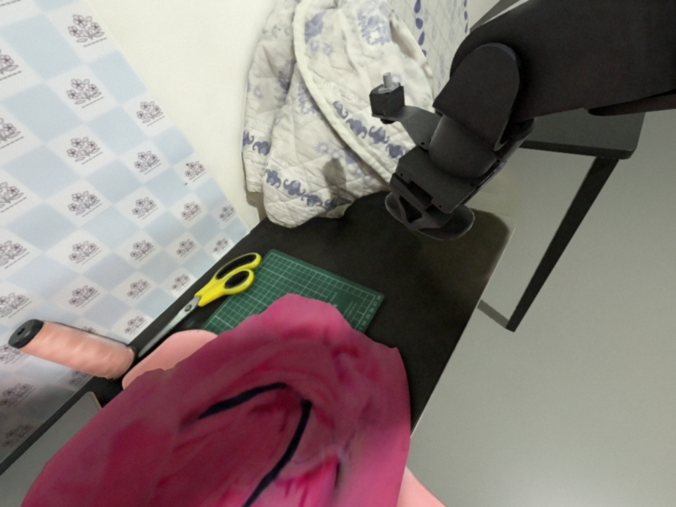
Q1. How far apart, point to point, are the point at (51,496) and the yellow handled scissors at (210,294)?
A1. around 268 millimeters

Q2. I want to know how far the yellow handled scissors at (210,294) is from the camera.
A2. around 420 millimeters

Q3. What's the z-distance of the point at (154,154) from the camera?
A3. around 367 millimeters

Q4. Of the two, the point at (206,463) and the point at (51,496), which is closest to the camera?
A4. the point at (51,496)

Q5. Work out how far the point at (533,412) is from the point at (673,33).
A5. around 1031 millimeters

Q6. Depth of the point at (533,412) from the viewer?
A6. around 825 millimeters

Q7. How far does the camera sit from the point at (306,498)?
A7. around 211 millimeters

